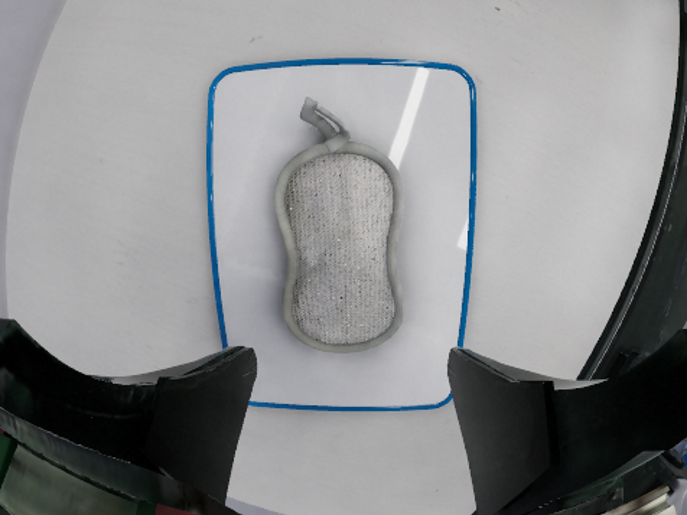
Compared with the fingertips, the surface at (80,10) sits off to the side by 0.300 m left.
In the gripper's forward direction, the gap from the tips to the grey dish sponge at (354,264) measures 0.099 m.
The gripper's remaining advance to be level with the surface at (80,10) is 0.245 m.
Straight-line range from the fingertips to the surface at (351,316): 0.116 m.
